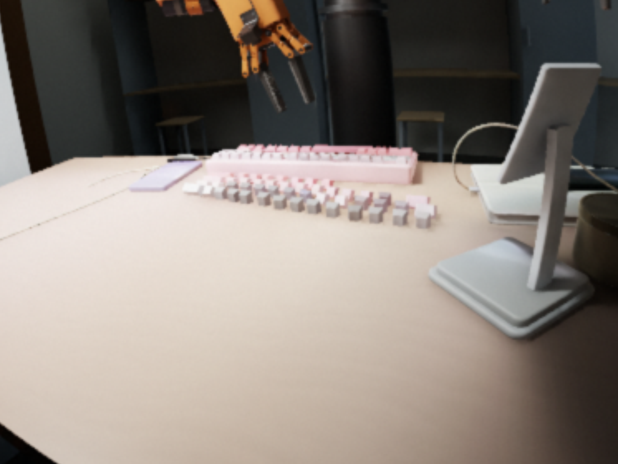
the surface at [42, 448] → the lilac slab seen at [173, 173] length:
62.0 cm.
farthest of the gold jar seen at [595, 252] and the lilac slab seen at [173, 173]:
The lilac slab.
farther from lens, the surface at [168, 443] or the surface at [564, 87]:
The surface at [564, 87].
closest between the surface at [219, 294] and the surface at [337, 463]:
The surface at [337, 463].
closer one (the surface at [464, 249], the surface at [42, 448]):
The surface at [42, 448].
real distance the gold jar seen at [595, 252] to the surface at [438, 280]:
16.9 cm.
